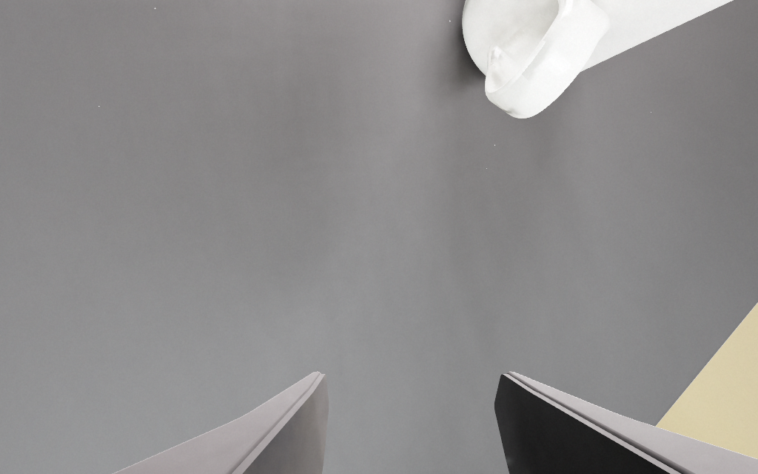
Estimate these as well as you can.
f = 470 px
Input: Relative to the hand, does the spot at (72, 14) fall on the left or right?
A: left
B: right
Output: A: left
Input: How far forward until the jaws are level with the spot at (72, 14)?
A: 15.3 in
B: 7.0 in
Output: B: 7.0 in
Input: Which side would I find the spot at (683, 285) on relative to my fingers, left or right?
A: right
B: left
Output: A: right
